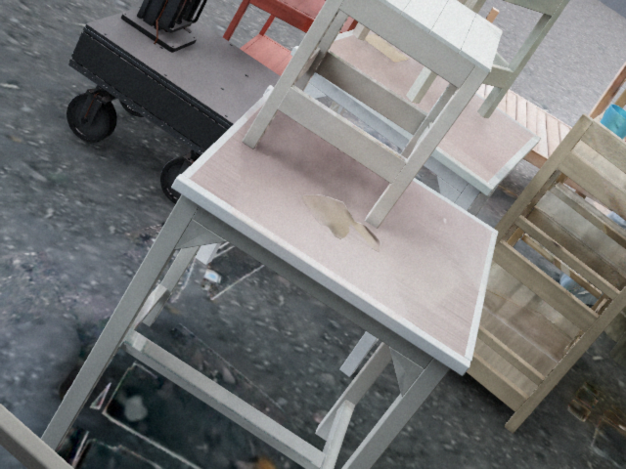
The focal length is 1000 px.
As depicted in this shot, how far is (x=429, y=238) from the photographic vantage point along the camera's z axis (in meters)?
2.00

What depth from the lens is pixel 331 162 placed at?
2046 millimetres

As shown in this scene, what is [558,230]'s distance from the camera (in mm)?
3123

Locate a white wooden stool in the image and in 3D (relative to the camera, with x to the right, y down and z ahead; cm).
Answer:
(460, 55), at (25.7, -31.3, 174.6)

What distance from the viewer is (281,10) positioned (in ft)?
10.95

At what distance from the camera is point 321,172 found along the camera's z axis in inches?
78.15

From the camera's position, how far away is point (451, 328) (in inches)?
69.22

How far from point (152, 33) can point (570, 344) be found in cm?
162.3

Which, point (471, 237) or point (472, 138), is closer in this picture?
point (471, 237)

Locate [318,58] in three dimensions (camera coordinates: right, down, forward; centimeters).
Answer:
(1.1, -37.0, 209.4)

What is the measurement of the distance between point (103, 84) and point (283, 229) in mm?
1321

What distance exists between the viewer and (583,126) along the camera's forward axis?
2605 mm

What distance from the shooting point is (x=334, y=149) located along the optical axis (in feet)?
6.91

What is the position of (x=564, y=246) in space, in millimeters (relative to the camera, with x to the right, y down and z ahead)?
(787, 38, 3125)

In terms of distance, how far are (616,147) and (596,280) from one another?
0.37 metres

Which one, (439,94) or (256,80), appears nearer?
(439,94)

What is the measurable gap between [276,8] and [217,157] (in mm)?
1653

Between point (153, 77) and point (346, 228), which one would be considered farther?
point (153, 77)
